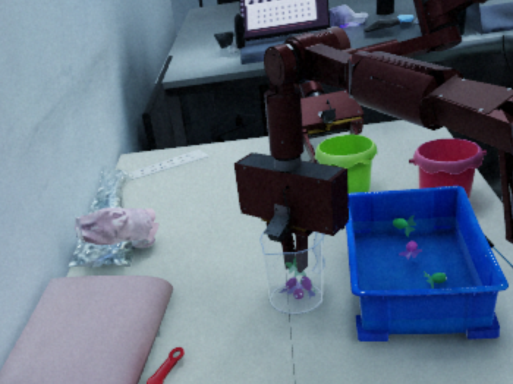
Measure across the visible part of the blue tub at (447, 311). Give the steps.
Physical size ~ 19.7 cm
Edges: (348, 270), (496, 260)
Apparent size = sqrt((496 - 348)**2 + (270 - 260)**2) = 148 px
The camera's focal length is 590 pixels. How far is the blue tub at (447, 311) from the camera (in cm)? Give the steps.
Distance from the camera = focal length * physical size / apparent size = 590 * 19.7 / 148 = 78.5 cm
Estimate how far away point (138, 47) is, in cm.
193.4
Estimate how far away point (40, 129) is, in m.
1.064
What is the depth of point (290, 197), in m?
0.825
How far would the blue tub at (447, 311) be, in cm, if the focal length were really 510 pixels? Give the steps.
Distance from the camera = focal length * physical size / apparent size = 510 * 19.7 / 148 = 67.9 cm
